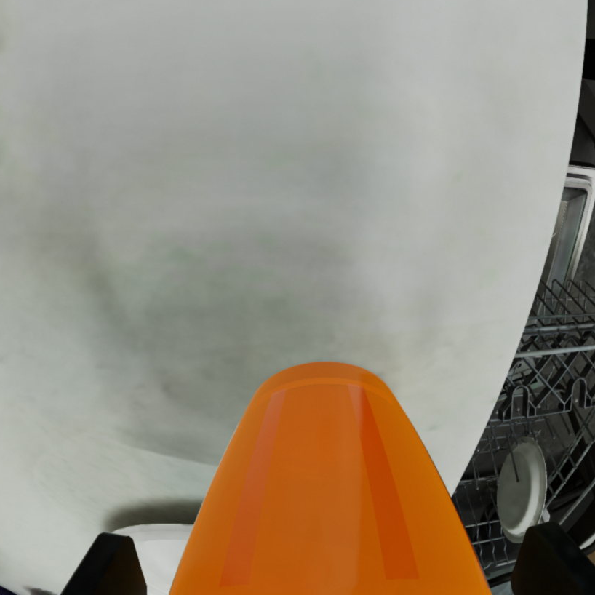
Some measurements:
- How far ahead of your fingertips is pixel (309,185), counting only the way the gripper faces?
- 2.4 cm.
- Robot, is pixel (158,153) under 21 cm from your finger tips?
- Yes.
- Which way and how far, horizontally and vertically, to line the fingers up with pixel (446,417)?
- Right 4.6 cm, then up 0.4 cm.
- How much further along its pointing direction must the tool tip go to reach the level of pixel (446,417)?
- 5.8 cm.
